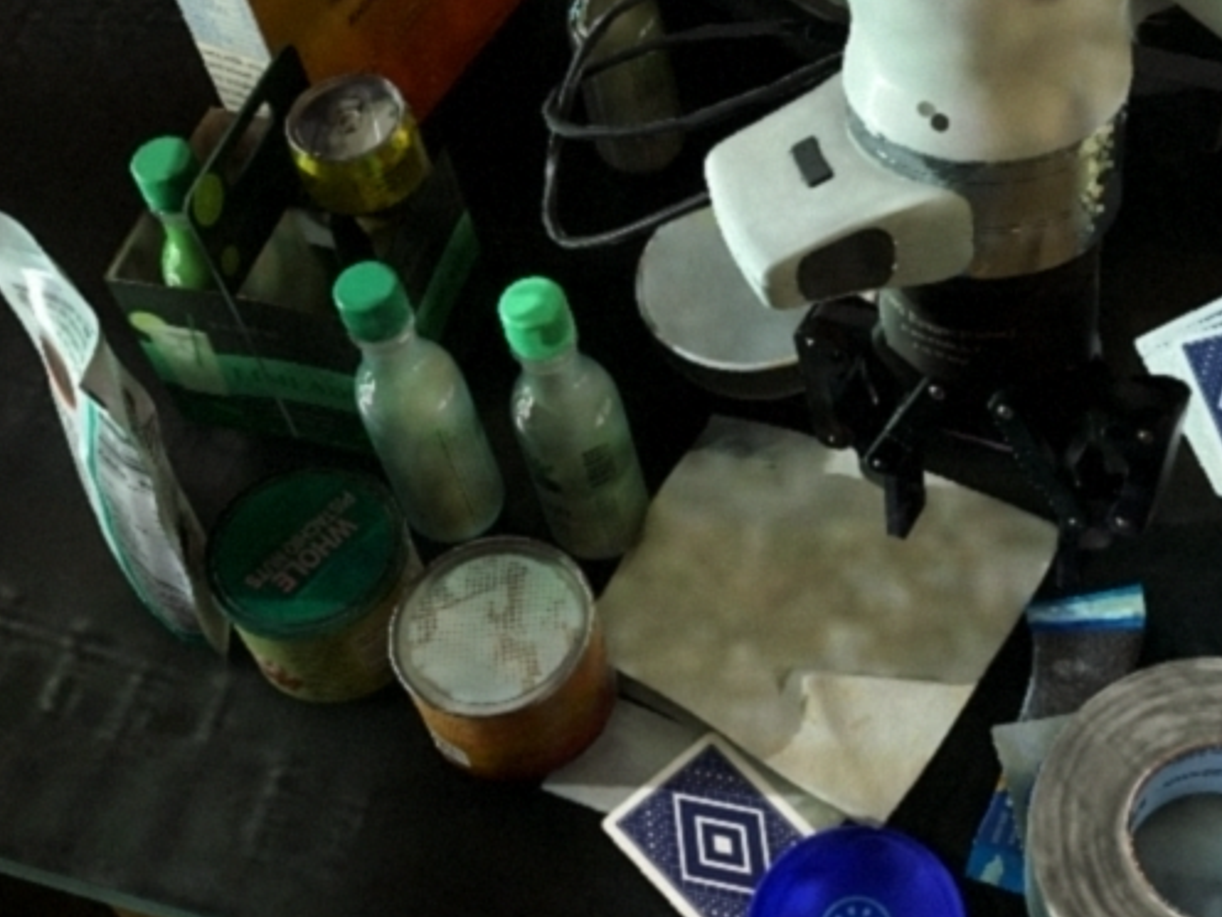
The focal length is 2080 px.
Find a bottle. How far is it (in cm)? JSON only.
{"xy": [432, 440], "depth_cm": 89.8}
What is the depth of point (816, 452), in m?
0.977
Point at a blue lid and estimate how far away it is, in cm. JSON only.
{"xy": [870, 893], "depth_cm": 84.5}
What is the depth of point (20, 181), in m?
1.127
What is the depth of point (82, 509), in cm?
99.5
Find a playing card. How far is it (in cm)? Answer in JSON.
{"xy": [695, 854], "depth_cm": 86.3}
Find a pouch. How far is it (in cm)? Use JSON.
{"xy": [72, 361], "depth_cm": 85.6}
